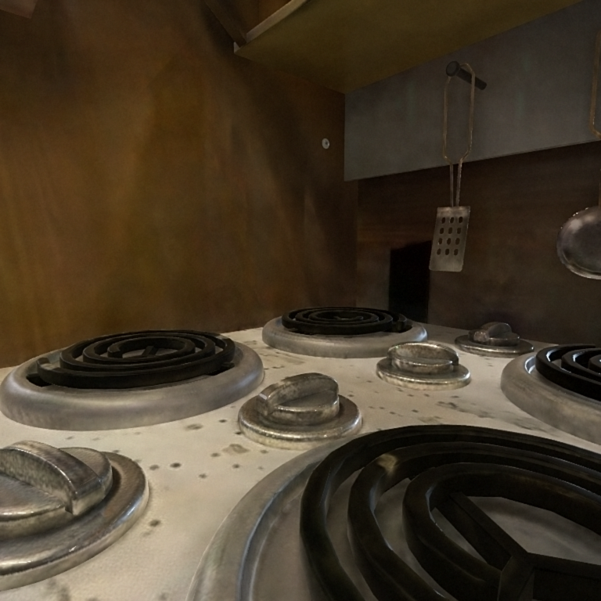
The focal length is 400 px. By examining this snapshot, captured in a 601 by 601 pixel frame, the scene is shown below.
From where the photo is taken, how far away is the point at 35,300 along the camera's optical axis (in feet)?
0.85

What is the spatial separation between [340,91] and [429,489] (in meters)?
0.41

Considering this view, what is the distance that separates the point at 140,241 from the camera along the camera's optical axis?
298mm

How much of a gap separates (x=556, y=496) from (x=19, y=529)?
0.13m

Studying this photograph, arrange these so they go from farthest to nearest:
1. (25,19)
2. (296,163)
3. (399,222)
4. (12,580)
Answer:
1. (399,222)
2. (296,163)
3. (25,19)
4. (12,580)

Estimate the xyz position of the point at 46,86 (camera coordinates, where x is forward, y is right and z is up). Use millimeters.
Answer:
(251, -159, 134)

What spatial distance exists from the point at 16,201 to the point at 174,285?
4.48 inches

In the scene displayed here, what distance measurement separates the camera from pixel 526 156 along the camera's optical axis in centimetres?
31.9

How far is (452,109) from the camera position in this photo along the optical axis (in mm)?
335

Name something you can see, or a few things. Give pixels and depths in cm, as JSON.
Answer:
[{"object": "hanging slotted spatula", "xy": [439, 260], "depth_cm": 31.0}, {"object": "hob knob", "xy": [303, 403], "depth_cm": 16.4}, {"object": "stove knob", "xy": [81, 480], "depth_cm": 10.3}]

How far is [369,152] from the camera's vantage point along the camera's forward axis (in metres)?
0.40

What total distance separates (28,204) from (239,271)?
0.16 metres

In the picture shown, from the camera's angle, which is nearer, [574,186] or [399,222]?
[574,186]

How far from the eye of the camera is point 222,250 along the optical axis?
344 millimetres

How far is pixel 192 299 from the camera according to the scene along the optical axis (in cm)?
33.0

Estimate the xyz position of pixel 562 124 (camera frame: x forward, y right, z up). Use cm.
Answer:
(27.8, 18.1, 12.2)

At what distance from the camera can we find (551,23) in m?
0.28

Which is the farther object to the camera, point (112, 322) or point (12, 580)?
point (112, 322)
